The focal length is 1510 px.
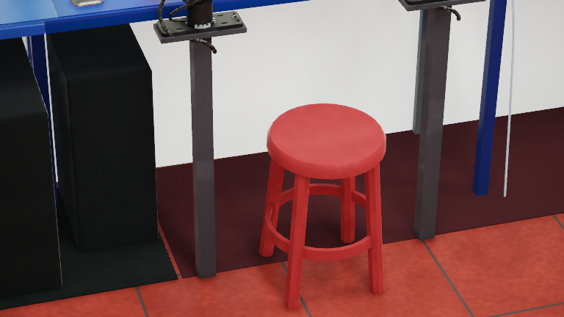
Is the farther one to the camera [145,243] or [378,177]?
[145,243]

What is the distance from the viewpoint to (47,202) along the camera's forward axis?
3.799 m

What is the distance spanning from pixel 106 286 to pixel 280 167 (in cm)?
55.4

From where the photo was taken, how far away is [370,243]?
152.13 inches

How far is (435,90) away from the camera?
3.903 m

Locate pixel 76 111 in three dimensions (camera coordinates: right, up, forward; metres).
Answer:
(-0.524, 0.120, 3.849)

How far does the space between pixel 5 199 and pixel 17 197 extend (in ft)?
0.102

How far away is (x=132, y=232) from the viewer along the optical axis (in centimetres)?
409.8

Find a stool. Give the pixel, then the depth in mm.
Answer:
[320,130], 3788 mm

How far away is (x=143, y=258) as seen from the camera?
160.13 inches

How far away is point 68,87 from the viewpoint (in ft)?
12.504

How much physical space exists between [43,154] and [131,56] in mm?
370

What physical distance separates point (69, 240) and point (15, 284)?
0.911 ft

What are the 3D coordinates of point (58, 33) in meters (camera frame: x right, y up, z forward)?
(-0.592, 0.332, 4.012)

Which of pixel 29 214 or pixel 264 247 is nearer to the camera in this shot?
pixel 29 214

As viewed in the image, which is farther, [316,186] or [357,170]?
[316,186]

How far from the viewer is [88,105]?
151.63 inches

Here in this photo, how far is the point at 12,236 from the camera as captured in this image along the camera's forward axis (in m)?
3.822
